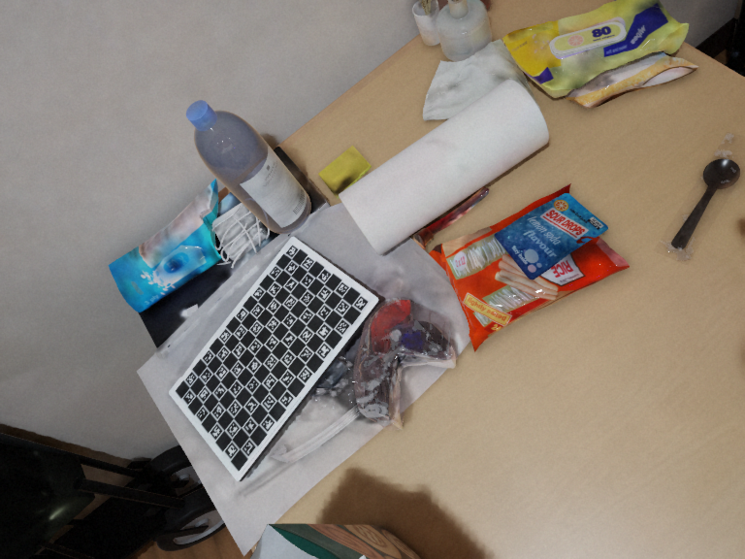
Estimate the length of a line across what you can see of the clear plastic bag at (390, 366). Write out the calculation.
True size ≈ 15.7 cm
Edge pixels: (358, 406), (436, 312)
Size in pixels = √((436 − 358)² + (406 − 312)²) = 122 px
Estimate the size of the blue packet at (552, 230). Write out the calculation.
True size ≈ 11.9 cm
Edge pixels: (512, 258), (585, 208)
Size in pixels = √((585 − 512)² + (258 − 208)²) = 88 px
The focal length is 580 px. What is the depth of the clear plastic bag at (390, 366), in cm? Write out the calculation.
Depth = focal length × true size / size in pixels = 580 × 15.7 / 122 = 74.6 cm
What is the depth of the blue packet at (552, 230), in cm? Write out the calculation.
Depth = focal length × true size / size in pixels = 580 × 11.9 / 88 = 78.4 cm
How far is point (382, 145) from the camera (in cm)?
92.6
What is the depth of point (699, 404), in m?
0.636
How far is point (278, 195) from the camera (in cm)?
80.9
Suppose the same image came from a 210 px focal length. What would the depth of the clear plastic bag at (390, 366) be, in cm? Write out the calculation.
Depth = focal length × true size / size in pixels = 210 × 15.7 / 122 = 27.0 cm
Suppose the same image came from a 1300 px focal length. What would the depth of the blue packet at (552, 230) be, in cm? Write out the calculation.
Depth = focal length × true size / size in pixels = 1300 × 11.9 / 88 = 175.8 cm
